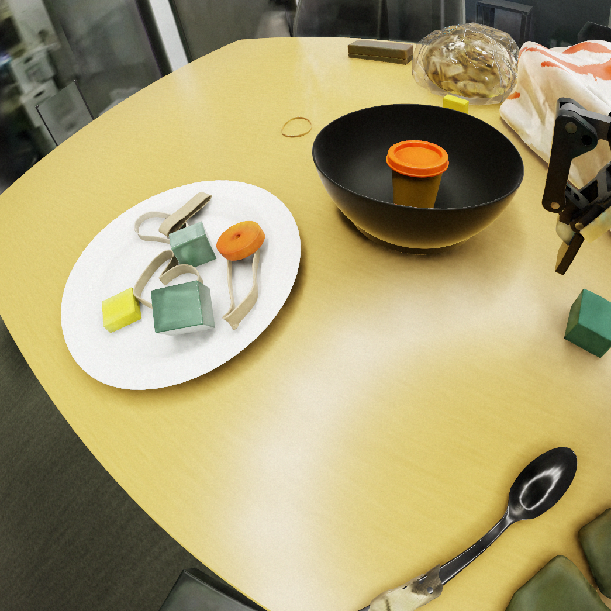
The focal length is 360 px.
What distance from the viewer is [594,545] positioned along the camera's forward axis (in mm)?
120

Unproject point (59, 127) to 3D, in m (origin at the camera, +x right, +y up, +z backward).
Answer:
(-0.678, 0.484, -0.723)

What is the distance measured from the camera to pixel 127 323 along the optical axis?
0.873ft

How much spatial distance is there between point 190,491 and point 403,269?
0.218 m

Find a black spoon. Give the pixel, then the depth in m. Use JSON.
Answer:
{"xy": [548, 482], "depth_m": 0.158}

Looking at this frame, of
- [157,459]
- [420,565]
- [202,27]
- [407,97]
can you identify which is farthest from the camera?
[202,27]

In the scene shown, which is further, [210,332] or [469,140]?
[469,140]

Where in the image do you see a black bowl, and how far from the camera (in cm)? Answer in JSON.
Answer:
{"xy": [480, 155], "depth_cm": 28.3}

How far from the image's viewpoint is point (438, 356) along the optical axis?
22.3cm

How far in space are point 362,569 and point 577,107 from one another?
0.261 meters

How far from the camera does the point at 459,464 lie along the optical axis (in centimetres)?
18.1

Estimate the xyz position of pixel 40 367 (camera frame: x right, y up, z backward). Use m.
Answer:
(-0.241, -0.061, -0.258)

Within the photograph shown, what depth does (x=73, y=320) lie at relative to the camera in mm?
263

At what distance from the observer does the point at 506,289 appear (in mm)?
243

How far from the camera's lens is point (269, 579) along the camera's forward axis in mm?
157

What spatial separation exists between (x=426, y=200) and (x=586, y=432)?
216mm

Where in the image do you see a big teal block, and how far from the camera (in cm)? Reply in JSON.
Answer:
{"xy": [168, 312], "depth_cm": 23.2}

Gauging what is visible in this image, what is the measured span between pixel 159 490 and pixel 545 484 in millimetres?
236

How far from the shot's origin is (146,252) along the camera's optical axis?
319 mm

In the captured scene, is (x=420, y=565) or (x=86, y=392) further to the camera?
(x=86, y=392)
